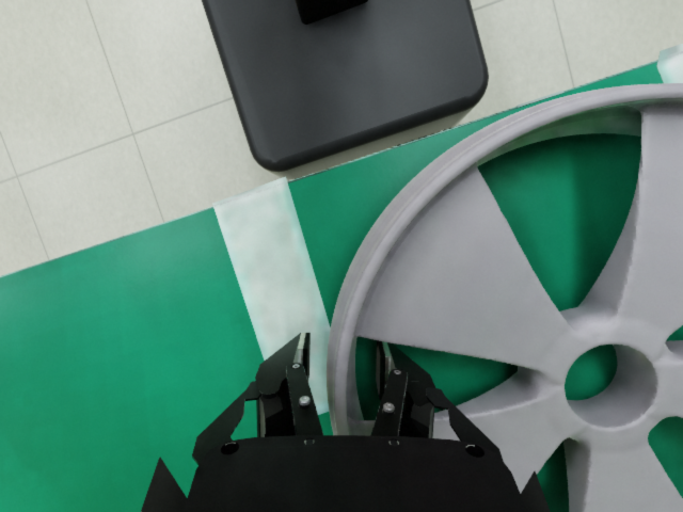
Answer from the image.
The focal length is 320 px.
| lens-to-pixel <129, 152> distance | 1038 millimetres |
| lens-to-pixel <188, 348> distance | 209 millimetres |
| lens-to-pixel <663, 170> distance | 143 millimetres |
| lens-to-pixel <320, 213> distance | 194 millimetres |
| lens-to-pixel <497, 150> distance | 160 millimetres |
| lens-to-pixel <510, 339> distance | 160 millimetres |
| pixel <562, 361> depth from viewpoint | 162 millimetres |
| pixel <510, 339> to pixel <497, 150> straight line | 96 millimetres |
